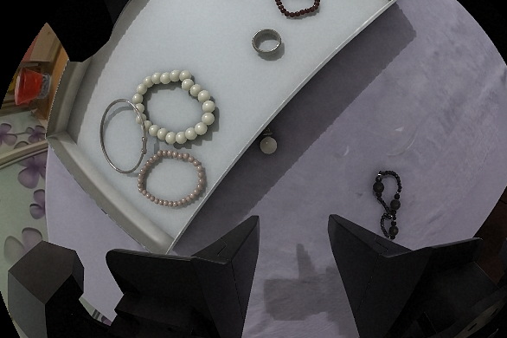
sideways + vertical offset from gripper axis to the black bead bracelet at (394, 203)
In the gripper frame, pointing the fingers straight at the black bead bracelet at (394, 203) calls for a shift of 4.0 in right and 0.5 in down.
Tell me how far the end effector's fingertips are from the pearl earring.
2.5 in, roughly.
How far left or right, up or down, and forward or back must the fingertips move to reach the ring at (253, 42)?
Head 1.1 in left, 4.7 in up and 2.2 in forward.
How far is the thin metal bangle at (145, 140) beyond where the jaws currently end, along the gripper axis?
2.0 in in the pointing direction.
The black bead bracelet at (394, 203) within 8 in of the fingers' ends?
Yes.
